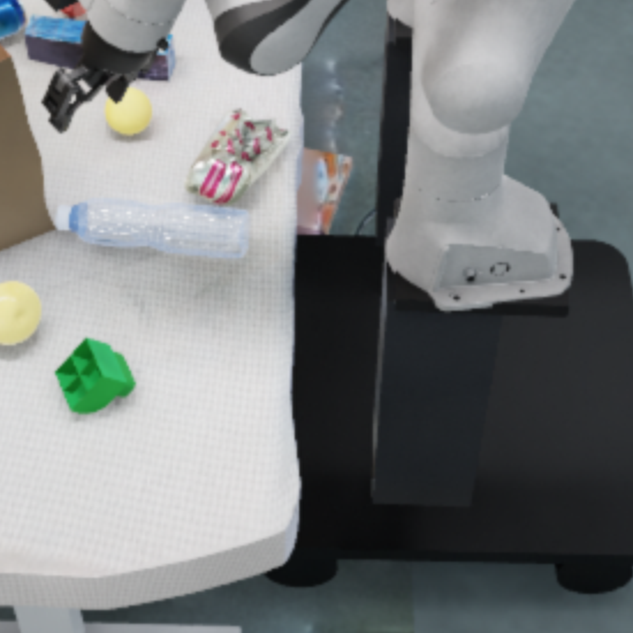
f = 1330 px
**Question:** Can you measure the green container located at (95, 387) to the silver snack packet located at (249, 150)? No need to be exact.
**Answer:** ~0.4 m

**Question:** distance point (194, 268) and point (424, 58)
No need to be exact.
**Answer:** ~0.4 m

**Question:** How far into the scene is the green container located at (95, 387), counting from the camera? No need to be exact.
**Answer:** ~1.4 m

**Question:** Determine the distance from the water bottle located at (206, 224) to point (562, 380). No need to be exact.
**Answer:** ~0.9 m

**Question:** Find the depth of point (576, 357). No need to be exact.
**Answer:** ~2.3 m

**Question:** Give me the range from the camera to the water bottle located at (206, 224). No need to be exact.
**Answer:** ~1.6 m

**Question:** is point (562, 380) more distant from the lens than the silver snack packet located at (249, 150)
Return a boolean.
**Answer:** true

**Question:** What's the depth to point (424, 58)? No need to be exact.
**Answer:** ~1.3 m

